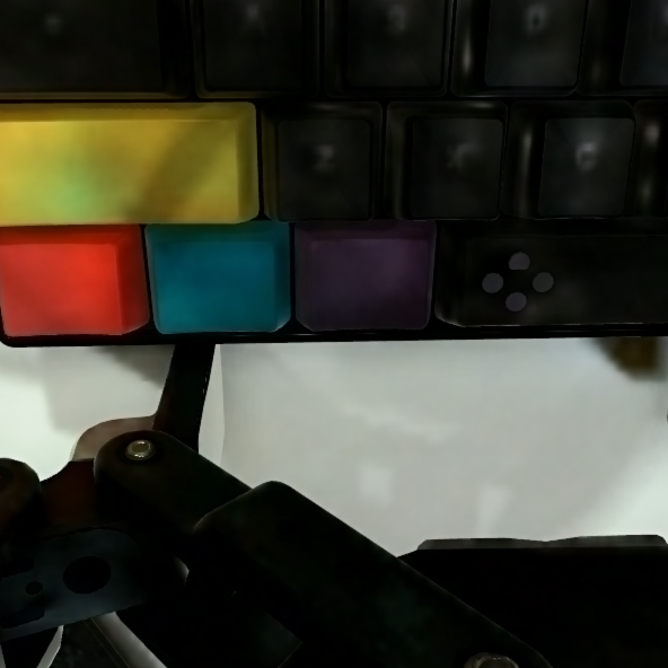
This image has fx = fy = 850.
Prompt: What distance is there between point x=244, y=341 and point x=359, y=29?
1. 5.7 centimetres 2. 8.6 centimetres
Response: 1.

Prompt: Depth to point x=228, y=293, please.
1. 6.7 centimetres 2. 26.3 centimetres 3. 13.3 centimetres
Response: 3.

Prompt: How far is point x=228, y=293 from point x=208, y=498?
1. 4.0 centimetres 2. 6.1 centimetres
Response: 1.

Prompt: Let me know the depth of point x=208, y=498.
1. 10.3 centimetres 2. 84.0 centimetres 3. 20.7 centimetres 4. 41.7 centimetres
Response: 1.

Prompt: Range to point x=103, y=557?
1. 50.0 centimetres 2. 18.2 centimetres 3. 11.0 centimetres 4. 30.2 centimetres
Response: 3.

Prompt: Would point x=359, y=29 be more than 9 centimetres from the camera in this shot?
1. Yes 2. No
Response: 1.

